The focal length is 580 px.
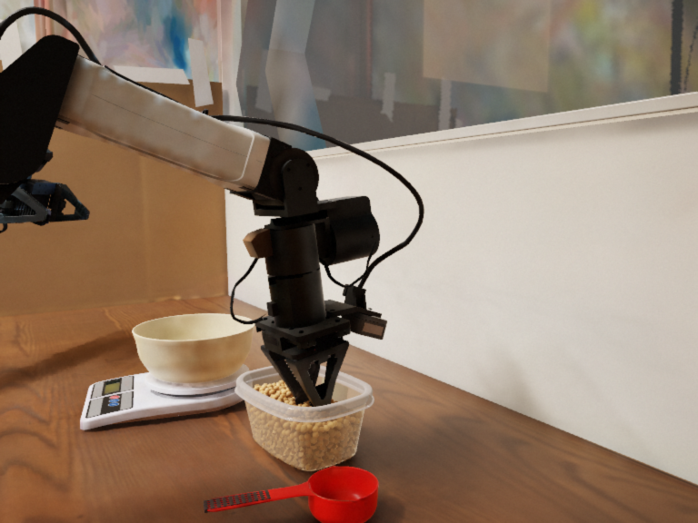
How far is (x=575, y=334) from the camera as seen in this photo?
0.69 meters

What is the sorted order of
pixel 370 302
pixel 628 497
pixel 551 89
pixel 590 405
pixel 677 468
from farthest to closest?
pixel 370 302 → pixel 551 89 → pixel 590 405 → pixel 677 468 → pixel 628 497

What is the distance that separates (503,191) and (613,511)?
1.325 feet

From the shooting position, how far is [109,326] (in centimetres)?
128.0

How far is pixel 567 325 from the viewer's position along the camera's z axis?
27.43 inches

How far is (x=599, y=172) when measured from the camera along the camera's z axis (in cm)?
64.8

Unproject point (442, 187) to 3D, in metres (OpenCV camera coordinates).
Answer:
(0.140, -0.112, 0.871)

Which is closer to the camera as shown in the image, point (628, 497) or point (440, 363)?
point (628, 497)

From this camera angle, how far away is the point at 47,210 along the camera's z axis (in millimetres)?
889

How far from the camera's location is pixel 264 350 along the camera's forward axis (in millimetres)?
639

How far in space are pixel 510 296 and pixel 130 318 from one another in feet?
3.11

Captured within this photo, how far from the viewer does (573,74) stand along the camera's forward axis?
27.87 inches

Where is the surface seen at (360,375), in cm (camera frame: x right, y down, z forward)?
(1.8, 18.4, 93.0)

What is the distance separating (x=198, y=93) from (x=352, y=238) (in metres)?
1.13

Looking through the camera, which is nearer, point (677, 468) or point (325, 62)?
point (677, 468)

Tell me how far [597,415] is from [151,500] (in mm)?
494

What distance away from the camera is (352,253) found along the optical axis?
0.63 metres
